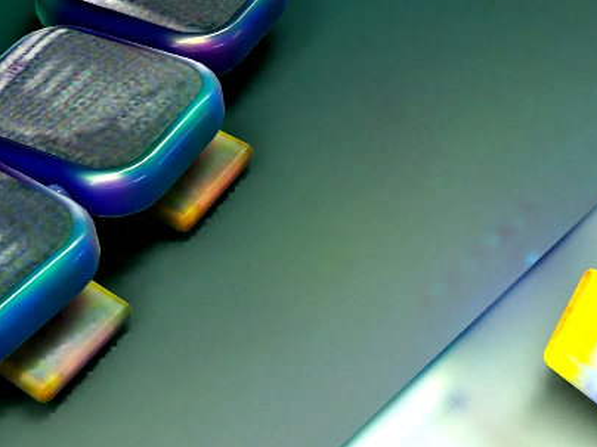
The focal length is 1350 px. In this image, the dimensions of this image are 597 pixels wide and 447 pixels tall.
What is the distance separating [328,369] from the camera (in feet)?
0.837

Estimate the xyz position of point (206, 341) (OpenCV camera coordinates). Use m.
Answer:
(-0.018, 0.022, 0.255)

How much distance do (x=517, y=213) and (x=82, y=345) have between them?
0.098 metres

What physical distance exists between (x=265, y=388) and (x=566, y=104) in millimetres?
104

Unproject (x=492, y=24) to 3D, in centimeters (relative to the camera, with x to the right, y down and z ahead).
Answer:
(4.5, -4.7, 31.8)

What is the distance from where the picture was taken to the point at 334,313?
263 millimetres

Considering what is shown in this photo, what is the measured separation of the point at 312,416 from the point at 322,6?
108mm

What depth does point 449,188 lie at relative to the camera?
0.939 feet

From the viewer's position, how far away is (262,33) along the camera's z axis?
0.287 m

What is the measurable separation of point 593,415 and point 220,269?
0.247 feet

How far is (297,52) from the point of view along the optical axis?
0.304m

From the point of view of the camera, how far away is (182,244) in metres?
0.268

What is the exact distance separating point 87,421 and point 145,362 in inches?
0.64

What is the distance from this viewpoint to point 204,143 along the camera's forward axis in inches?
10.33

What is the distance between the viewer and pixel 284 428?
0.246 meters

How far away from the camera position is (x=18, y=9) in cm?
30.0

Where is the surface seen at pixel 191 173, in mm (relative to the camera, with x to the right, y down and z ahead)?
(-22, -10, 272)

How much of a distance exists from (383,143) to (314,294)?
0.043 metres
